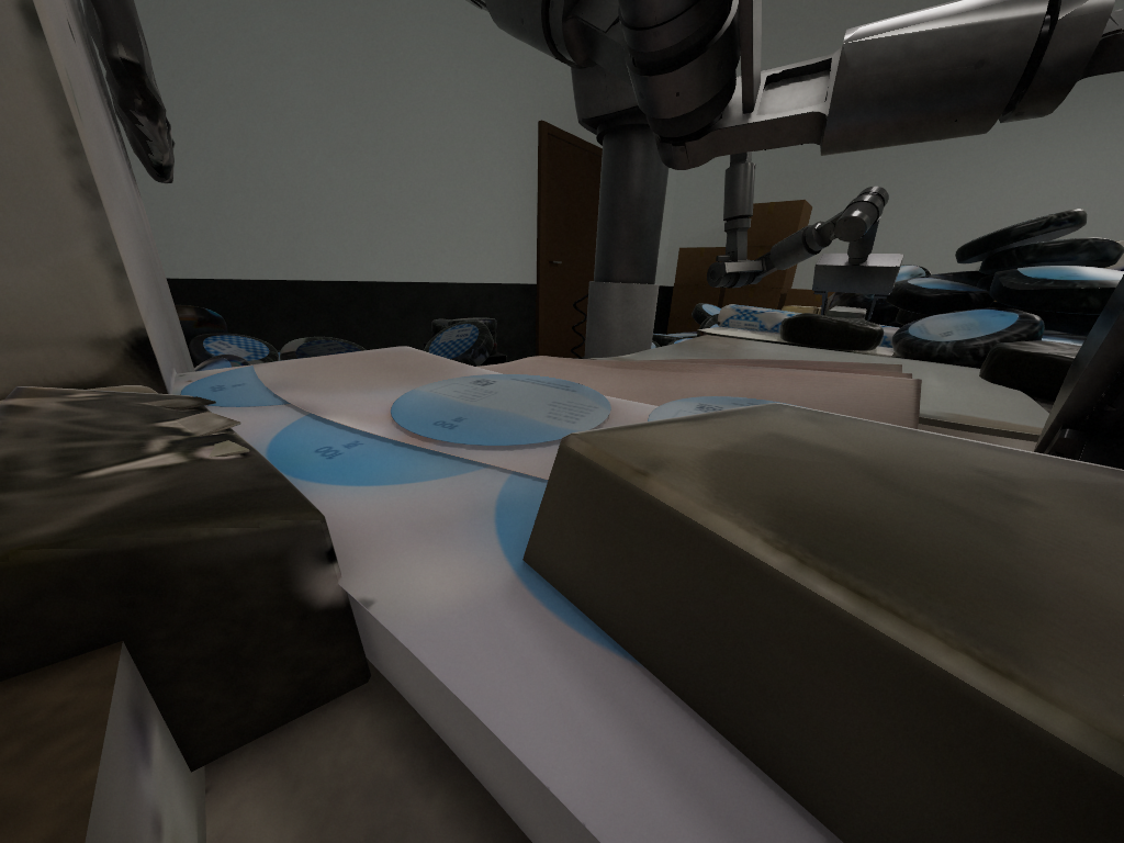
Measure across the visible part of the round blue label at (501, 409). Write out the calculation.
Actual size ≈ 14.5 cm
Edge pixels: (390, 409), (611, 409)
Apparent size = 611 − 390 = 221 px
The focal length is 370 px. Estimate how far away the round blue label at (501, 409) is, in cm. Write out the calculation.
Depth = focal length × actual size / apparent size = 370 × 14.5 / 221 = 24.3 cm
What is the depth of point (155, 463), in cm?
11.7
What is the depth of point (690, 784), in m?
0.07
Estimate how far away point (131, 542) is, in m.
0.08
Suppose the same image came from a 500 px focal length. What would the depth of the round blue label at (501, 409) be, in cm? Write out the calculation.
Depth = focal length × actual size / apparent size = 500 × 14.5 / 221 = 32.8 cm
